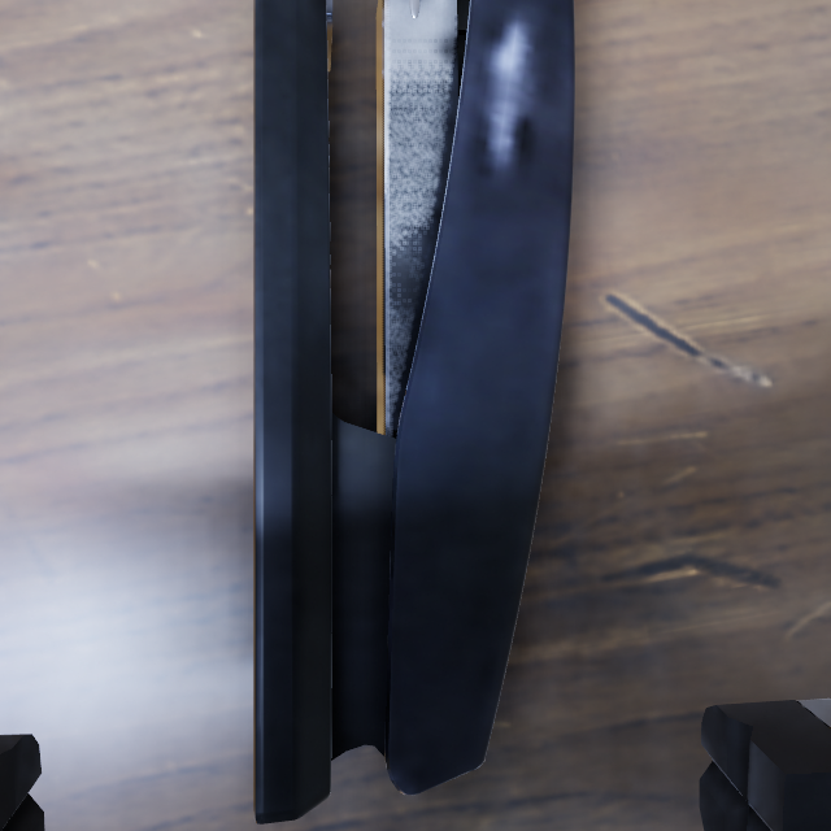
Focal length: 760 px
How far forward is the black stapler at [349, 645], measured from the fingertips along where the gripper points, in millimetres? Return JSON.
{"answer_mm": 33}
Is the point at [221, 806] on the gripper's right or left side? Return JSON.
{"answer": "left"}
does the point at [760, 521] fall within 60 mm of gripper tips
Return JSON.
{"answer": false}
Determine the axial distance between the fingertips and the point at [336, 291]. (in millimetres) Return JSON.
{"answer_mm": 75}
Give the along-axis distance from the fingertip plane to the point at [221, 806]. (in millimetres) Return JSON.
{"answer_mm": 57}
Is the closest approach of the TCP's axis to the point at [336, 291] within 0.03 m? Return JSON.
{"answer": false}
